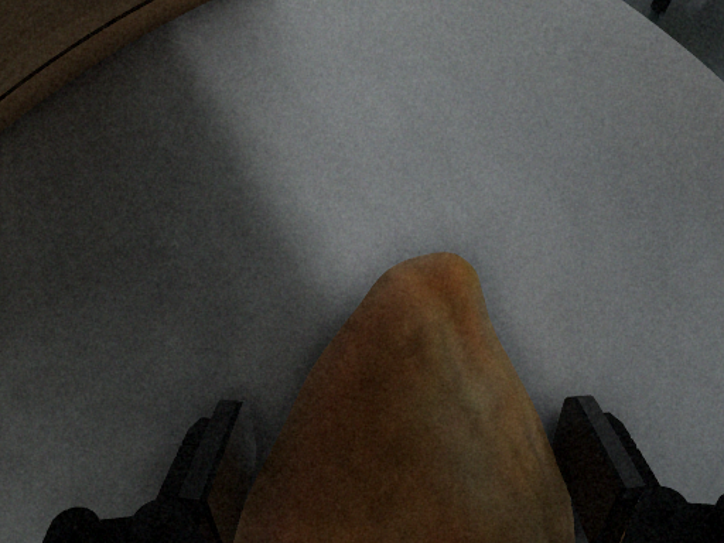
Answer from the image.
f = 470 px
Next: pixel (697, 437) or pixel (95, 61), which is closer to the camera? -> pixel (697, 437)
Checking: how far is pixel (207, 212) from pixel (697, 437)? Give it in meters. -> 0.188 m
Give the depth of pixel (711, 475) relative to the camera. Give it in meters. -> 0.123 m
